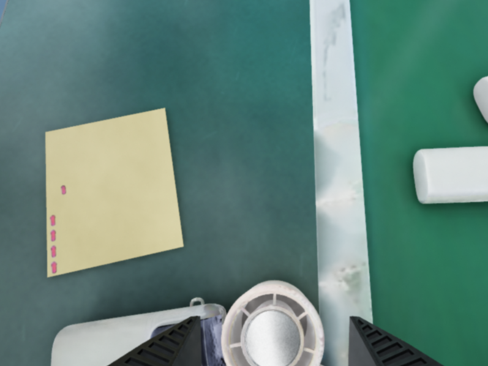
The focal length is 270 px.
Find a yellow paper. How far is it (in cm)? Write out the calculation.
Position in the image: (100, 199)
Edges: (46, 200), (175, 183)
Apparent size = sqrt((175 - 46)**2 + (200 - 183)**2) = 130 px
Real size ~ 10.2 cm
Distance from the camera = focal length * real size / apparent size = 270 * 10.2 / 130 = 21.2 cm
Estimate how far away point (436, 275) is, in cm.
21.6
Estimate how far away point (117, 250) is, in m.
0.208
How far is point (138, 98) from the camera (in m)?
0.243
